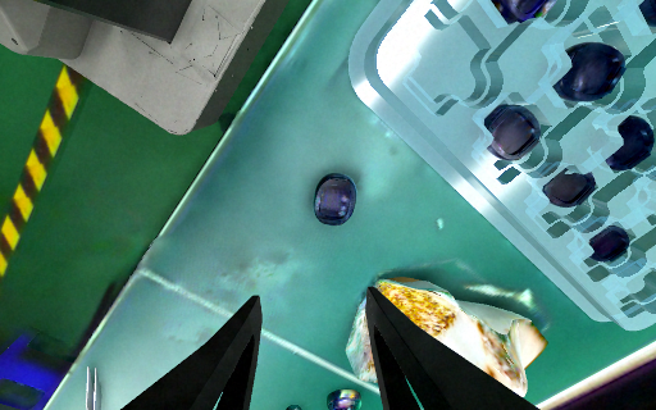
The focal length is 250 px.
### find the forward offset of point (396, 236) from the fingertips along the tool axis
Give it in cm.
5.6 cm.

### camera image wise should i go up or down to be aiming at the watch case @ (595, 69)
Up.

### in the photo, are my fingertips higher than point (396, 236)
No.

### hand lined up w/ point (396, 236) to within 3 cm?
No.

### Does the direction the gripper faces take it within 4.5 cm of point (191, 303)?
No.

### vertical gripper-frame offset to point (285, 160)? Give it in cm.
4.8 cm up.

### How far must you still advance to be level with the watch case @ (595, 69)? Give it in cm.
4.4 cm.

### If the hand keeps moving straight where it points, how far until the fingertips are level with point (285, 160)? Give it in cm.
5.7 cm.

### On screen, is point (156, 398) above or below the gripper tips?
Below.

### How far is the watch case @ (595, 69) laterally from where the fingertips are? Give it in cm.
13.4 cm right.

